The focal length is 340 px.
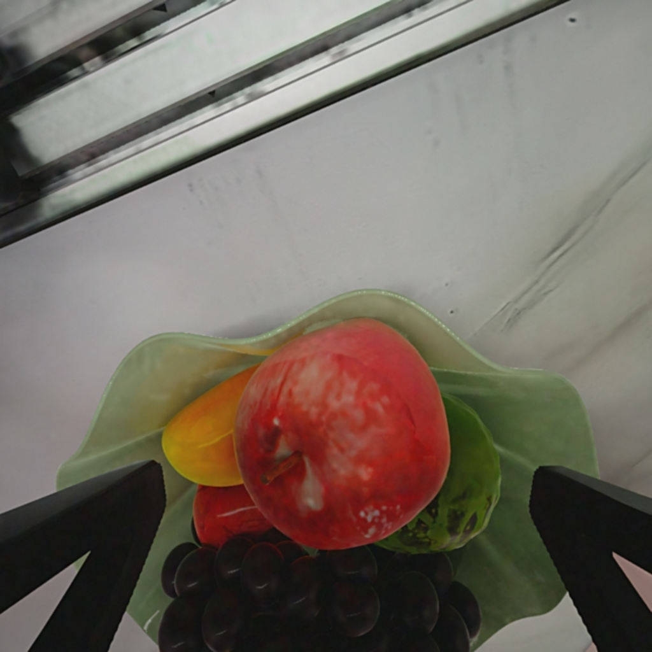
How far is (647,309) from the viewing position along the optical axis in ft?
0.562

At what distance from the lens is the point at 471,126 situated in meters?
0.138

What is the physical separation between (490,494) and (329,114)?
6.23 inches

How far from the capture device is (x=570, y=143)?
14.1cm

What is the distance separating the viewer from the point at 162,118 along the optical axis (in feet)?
0.474

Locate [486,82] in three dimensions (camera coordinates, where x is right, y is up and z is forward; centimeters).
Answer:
(6.2, 9.4, 13.2)

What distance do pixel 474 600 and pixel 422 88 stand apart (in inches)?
8.53

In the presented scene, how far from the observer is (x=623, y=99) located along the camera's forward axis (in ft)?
0.443

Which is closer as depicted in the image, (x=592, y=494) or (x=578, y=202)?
(x=592, y=494)

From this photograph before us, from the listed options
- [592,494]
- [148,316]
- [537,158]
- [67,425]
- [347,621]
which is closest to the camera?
[592,494]

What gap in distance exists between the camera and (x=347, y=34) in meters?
0.134

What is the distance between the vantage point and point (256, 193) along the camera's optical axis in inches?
5.83

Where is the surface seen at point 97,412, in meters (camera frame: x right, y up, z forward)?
(-0.075, -0.029, 0.113)

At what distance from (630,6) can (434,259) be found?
0.109 meters

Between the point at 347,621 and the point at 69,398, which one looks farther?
the point at 69,398

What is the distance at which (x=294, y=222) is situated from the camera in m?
0.153

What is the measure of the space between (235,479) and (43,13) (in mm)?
190

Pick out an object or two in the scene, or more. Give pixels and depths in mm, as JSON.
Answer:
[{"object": "round red fruit", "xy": [357, 444], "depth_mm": 79}]
